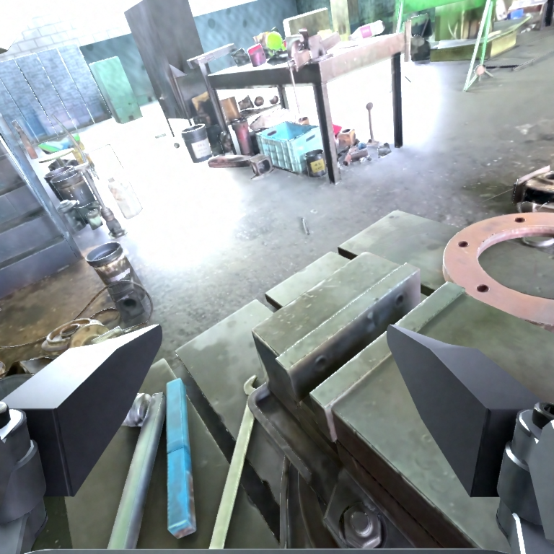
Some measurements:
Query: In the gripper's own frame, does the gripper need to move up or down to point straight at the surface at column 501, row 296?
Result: down
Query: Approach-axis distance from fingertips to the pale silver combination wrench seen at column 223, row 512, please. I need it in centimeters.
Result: 14.8
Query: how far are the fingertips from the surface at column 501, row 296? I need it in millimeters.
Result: 441
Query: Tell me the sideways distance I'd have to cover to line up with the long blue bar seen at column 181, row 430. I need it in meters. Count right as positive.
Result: -0.109
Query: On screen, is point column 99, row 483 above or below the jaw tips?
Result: below
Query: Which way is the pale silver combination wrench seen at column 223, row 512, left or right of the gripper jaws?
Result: left
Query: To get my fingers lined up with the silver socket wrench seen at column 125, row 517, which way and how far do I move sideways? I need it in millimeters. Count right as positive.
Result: -147
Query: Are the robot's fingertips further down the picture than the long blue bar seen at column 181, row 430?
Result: no
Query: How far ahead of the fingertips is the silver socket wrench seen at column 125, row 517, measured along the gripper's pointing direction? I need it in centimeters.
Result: 15.0
